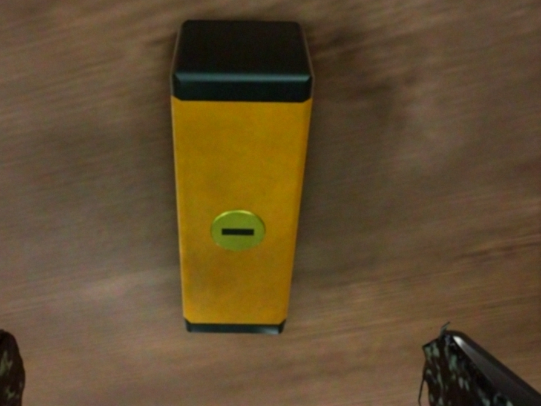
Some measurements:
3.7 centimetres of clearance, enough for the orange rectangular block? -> Yep
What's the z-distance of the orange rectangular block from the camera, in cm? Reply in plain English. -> The orange rectangular block appears at a camera distance of 10.9 centimetres.
